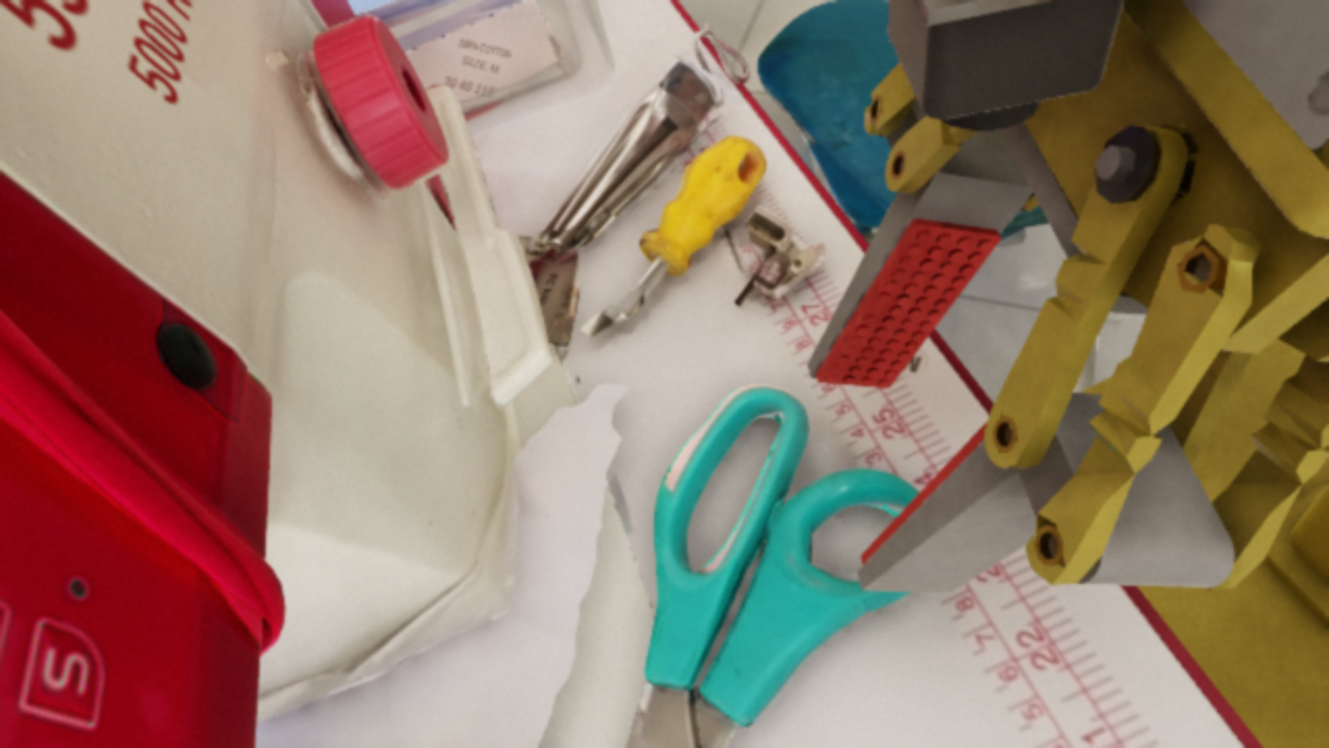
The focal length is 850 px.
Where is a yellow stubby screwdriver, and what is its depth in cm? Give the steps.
Pixel: (721, 173)
Edge pixels: (628, 319), (747, 137)
Size in the image = sqrt((747 - 628)**2 + (319 - 137)**2) = 217 px
Physical size ~ 8.3 cm
Distance = focal length * physical size / size in the image = 850 * 8.3 / 217 = 32.5 cm
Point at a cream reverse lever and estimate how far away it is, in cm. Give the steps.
Pixel: (501, 302)
Edge pixels: (461, 248), (517, 235)
Size in the image = sqrt((517 - 461)**2 + (248 - 235)**2) = 57 px
Physical size ~ 1.7 cm
Distance = focal length * physical size / size in the image = 850 * 1.7 / 57 = 25.4 cm
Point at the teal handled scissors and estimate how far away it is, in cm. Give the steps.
Pixel: (779, 622)
Edge pixels: (761, 716), (799, 401)
Size in the image = sqrt((799 - 761)**2 + (716 - 401)**2) = 317 px
Physical size ~ 9.2 cm
Distance = focal length * physical size / size in the image = 850 * 9.2 / 317 = 24.7 cm
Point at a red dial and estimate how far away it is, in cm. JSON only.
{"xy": [358, 67], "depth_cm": 21.4}
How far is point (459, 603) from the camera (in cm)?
23.8
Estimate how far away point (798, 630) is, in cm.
22.2
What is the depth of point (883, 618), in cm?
22.8
